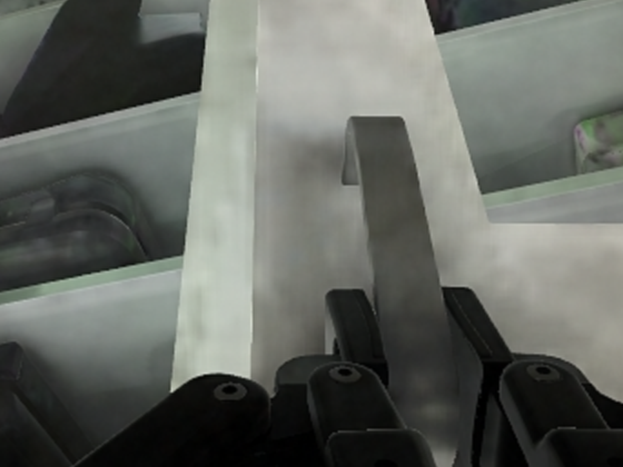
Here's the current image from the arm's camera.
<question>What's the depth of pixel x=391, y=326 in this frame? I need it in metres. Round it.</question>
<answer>0.15</answer>
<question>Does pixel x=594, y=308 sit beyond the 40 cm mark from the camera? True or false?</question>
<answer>False.</answer>
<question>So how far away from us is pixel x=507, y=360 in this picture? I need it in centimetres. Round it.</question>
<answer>14</answer>
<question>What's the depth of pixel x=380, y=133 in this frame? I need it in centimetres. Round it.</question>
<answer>20</answer>
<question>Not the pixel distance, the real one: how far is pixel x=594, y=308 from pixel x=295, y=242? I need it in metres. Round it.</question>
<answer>0.07</answer>
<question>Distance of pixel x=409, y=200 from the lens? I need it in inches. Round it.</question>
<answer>7</answer>
